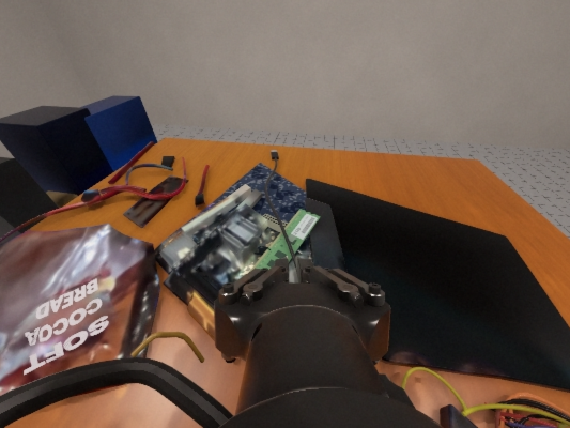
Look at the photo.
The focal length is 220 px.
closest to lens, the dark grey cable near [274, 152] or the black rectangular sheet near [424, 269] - the black rectangular sheet
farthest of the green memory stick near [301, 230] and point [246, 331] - the green memory stick near [301, 230]
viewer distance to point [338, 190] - 36.0 cm
